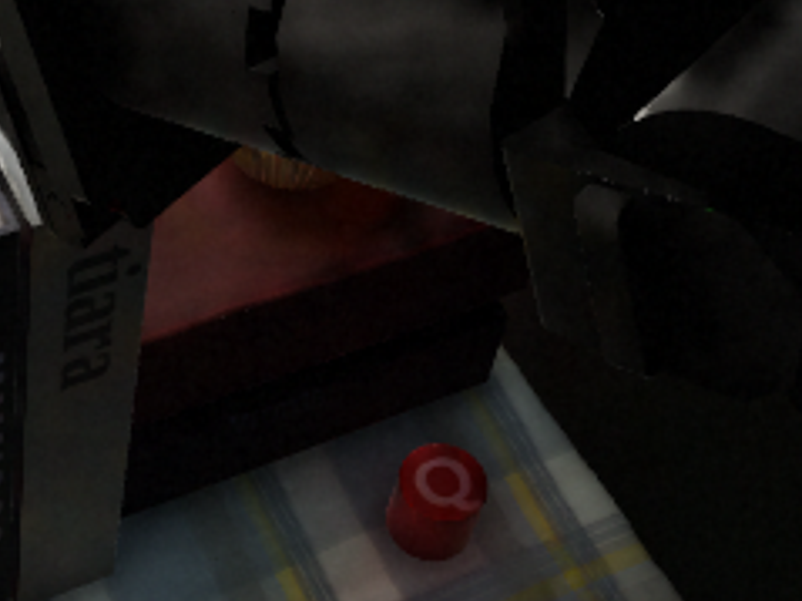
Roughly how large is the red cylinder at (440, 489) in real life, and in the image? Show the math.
True size ≈ 3.9 cm
Opposite edges: (419, 556), (455, 446)
Size in pixels = √((455 - 419)² + (556 - 446)²) = 116 px
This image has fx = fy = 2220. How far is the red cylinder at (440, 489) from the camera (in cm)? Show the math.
Depth = focal length · true size / size in pixels = 2220 · 3.9 / 116 = 74.6 cm
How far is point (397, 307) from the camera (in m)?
0.724
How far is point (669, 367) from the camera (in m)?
0.330
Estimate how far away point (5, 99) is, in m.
0.444
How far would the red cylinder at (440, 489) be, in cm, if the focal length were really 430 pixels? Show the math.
Depth = focal length · true size / size in pixels = 430 · 3.9 / 116 = 14.5 cm
